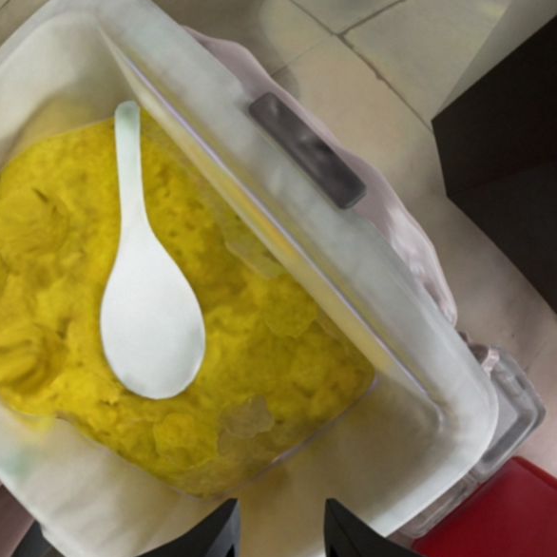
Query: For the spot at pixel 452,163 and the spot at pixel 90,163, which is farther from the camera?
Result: the spot at pixel 452,163
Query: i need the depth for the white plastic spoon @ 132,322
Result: 0.198 metres
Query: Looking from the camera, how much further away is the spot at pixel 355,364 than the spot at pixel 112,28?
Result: 0.106 metres
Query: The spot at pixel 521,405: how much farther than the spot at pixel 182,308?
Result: 0.149 metres
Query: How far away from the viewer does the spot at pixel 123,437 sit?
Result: 0.208 metres
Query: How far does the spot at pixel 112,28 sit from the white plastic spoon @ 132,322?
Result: 0.164 metres
